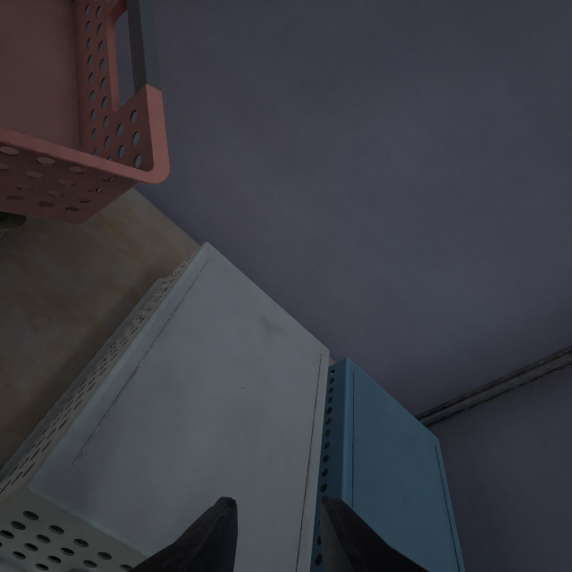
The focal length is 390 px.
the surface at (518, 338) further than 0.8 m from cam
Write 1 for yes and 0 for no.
0
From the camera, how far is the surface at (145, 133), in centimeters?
It's about 22.2 cm away.
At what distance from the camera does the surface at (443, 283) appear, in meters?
The surface at (443, 283) sits about 0.535 m away.
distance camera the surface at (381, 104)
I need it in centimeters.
About 43.2 cm from the camera.
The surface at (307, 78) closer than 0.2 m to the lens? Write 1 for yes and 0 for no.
0
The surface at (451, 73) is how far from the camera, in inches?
Its depth is about 16.1 in.
